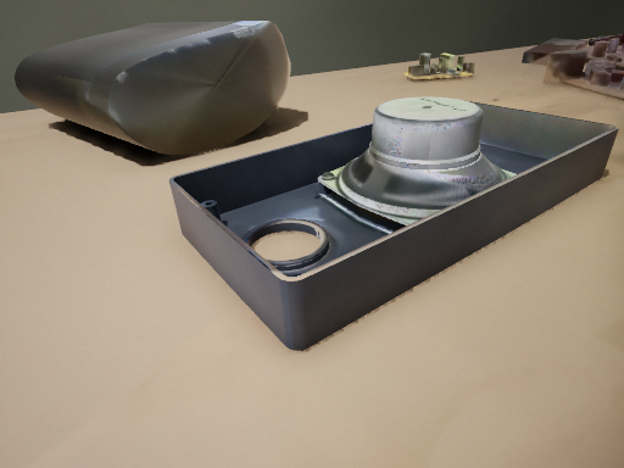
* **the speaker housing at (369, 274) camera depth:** 9.7 cm.
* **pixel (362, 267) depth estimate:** 9.4 cm.
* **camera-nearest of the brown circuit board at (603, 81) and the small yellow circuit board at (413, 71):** The brown circuit board.
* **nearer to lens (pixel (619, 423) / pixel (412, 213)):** Pixel (619, 423).
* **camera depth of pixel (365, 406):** 8.1 cm.
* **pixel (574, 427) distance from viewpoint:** 7.5 cm.
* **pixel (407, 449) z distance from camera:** 7.3 cm.
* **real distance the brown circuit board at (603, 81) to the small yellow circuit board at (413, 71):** 15.2 cm.
